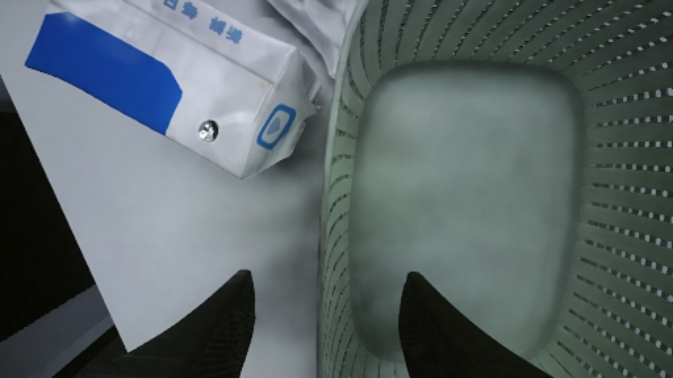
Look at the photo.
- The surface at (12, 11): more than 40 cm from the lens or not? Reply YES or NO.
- NO
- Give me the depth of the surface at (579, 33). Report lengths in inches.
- 6.0 in
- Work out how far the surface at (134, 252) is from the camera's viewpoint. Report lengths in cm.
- 21.1 cm
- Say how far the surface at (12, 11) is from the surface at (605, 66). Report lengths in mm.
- 310 mm
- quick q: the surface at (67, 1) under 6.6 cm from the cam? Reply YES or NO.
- NO
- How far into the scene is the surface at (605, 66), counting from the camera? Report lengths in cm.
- 16.7 cm
